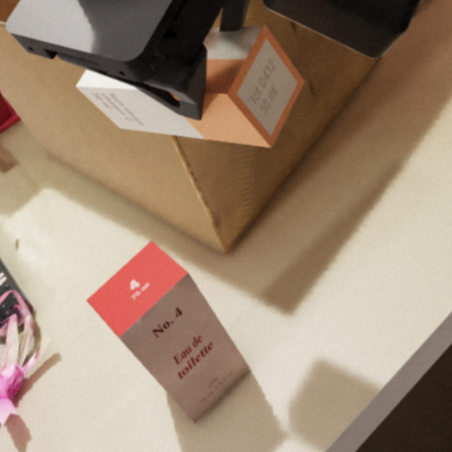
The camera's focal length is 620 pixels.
Q: Does the width of the red box near [171, 351] exceed 10 cm? Return JSON.
A: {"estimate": false}
Q: Along the viewing direction, how far away is the red box near [171, 351] (centimetres)? Return JSON.
A: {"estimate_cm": 41.6}
